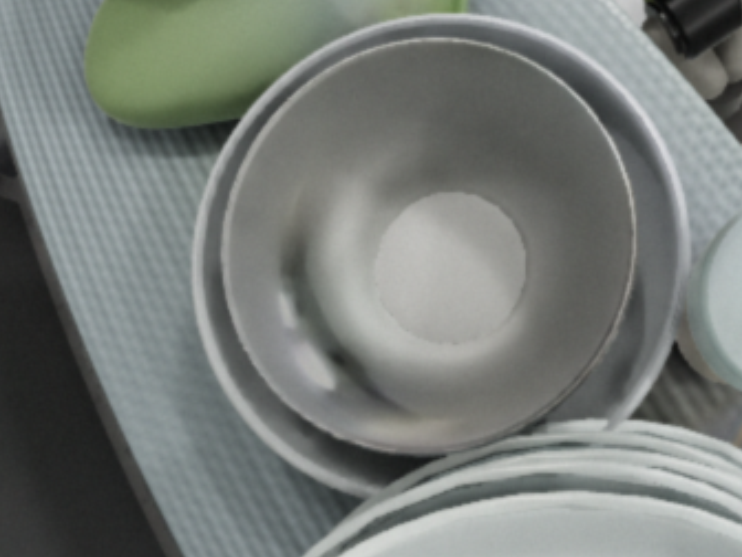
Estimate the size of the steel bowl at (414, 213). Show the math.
Actual span ≈ 13.1 cm
Opposite edges: (279, 397), (580, 96)
Apparent span = √((580 - 279)² + (397 - 96)²) = 426 px
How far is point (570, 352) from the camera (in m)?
0.212
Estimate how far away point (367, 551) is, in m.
0.157
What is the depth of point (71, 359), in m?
1.785
